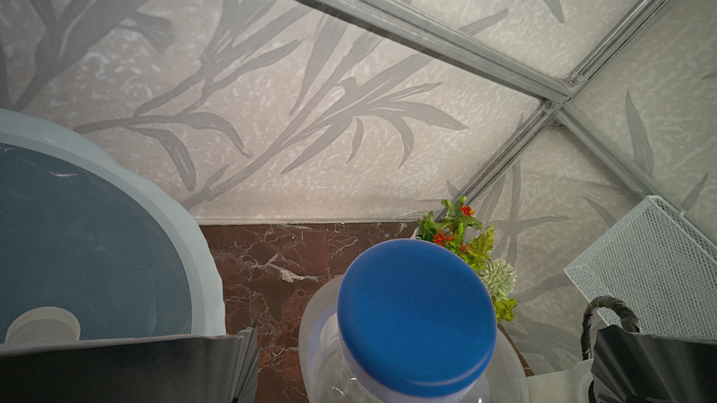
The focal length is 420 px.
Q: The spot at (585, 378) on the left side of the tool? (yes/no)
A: No
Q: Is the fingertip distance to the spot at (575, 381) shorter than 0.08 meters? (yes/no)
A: No
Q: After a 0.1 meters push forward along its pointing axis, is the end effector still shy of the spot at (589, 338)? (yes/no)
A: Yes
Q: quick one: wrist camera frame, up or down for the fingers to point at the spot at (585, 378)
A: Down, as the camera sees it.
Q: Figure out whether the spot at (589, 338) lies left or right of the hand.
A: Right.
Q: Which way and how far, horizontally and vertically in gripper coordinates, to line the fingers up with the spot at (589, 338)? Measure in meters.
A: The gripper should go 0.185 meters to the right and 0.112 meters down.
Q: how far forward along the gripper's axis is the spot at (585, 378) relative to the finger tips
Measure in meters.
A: About 0.102 meters along the axis.
